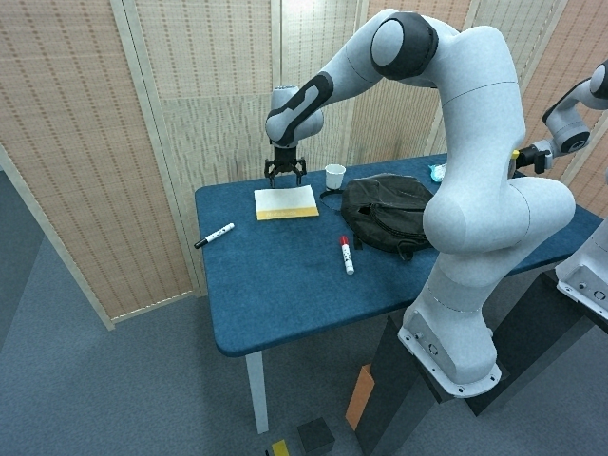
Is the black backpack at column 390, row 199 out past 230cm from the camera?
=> Nope
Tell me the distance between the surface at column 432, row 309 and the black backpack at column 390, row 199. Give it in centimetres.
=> 50.5cm
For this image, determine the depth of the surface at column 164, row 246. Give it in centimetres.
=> 135.9cm
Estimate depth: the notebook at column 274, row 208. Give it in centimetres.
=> 105.9cm
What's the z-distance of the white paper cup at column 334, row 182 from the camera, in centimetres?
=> 113.9cm
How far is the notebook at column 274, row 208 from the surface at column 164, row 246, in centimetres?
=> 61.7cm
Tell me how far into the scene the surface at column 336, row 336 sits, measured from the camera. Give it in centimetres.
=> 149.7cm
